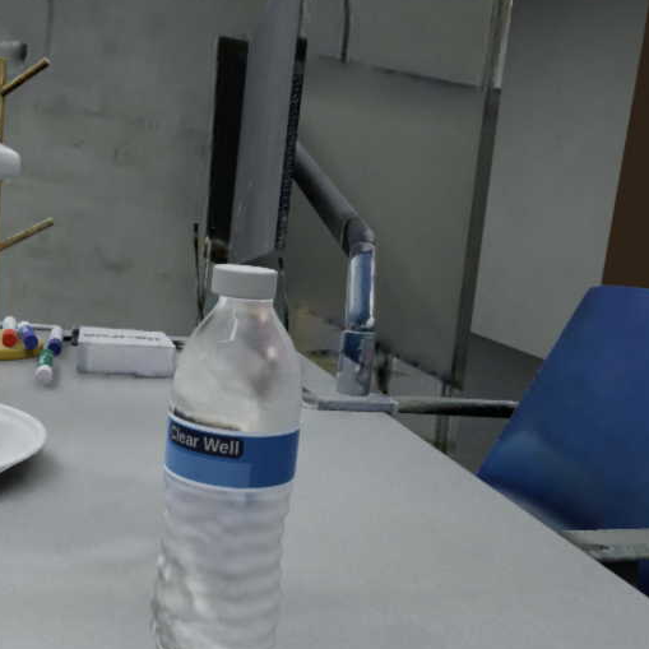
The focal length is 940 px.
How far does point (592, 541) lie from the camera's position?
925 mm

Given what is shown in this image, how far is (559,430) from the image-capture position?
1.330 metres

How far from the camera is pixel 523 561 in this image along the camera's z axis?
2.118ft

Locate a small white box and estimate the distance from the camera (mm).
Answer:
(143,352), 1061 mm

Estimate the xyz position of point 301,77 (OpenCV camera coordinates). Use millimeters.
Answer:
(-27, -273, 1057)

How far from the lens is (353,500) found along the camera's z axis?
726 mm

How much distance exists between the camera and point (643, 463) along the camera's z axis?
119.3cm

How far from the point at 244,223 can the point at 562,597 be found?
44.63 inches

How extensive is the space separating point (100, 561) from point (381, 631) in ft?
0.564

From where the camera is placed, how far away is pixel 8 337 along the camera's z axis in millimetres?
1069

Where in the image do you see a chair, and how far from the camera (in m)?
(631, 495), 1.178 m

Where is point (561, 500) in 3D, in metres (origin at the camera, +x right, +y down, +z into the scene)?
(0.306, 0.231, 1.261)

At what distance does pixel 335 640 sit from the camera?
49.4 cm

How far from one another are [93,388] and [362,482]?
1.161ft

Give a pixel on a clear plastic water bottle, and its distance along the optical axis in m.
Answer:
[256,437], 0.413 m

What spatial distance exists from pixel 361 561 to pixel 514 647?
12.1cm

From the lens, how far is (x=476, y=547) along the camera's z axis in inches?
25.98
